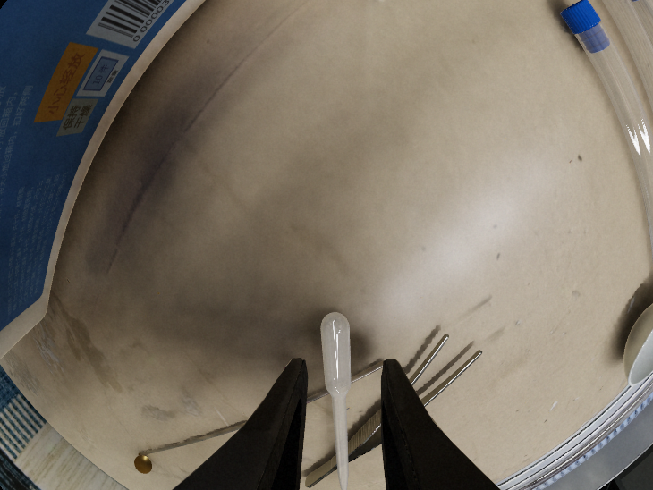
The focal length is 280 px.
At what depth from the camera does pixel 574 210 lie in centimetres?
8.3

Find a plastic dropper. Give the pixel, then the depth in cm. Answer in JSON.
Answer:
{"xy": [334, 377], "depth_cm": 9.8}

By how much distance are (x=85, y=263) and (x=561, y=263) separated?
22.1cm

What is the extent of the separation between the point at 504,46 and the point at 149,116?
13.1cm

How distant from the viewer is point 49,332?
0.129 metres

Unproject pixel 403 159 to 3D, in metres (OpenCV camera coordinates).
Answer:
(0.024, -0.027, 0.084)

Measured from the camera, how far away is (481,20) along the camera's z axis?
0.066 metres

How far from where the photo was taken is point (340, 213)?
0.091 m

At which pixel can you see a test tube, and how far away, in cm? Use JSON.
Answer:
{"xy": [630, 129], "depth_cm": 6.1}

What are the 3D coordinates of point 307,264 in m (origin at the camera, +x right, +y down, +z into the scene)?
(-0.007, 0.007, 0.097)

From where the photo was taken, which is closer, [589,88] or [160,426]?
[589,88]

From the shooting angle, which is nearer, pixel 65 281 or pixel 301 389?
pixel 301 389

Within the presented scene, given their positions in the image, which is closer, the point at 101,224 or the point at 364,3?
the point at 364,3

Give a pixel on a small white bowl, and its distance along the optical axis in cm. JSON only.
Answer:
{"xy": [631, 362], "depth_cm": 8.2}

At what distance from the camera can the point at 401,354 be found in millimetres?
107

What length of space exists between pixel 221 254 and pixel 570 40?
0.165 metres

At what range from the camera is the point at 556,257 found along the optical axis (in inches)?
3.53

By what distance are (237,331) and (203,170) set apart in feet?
0.211

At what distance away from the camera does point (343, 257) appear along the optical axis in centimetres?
9.6

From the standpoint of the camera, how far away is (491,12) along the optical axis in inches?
2.52

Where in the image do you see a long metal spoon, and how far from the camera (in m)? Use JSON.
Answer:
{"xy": [142, 467], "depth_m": 0.157}
